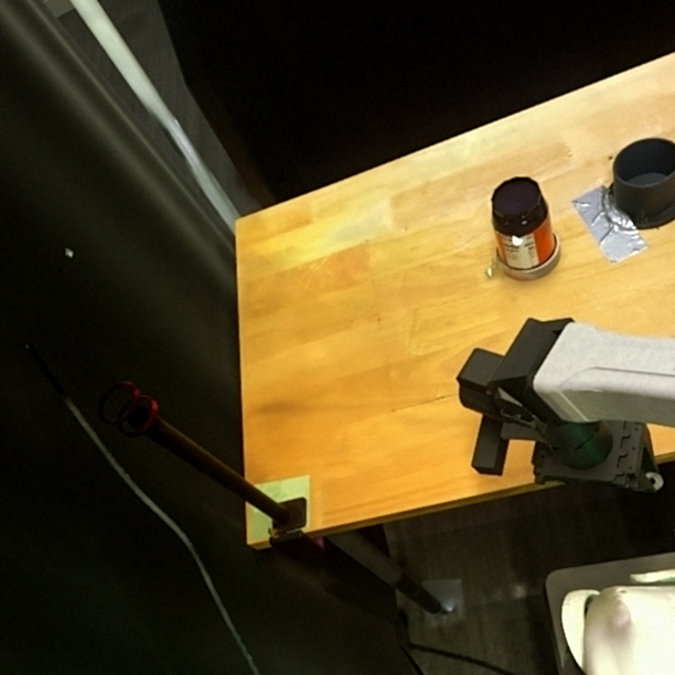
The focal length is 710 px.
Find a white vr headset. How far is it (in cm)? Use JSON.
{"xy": [674, 674], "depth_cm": 54.4}
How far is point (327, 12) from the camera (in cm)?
120.6
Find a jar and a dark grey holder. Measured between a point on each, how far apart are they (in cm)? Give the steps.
Jar: pixel (515, 216), depth ~ 86.8 cm
Dark grey holder: pixel (653, 197), depth ~ 89.7 cm
Gap across the image ~ 18.6 cm
Depth gap = 89.7 - 86.8 = 2.9 cm
Straight-line distance = sqrt(gap across the image**2 + depth gap**2) = sqrt(18.6**2 + 2.9**2) = 18.8 cm
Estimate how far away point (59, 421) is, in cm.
69.7
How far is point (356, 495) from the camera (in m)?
0.942
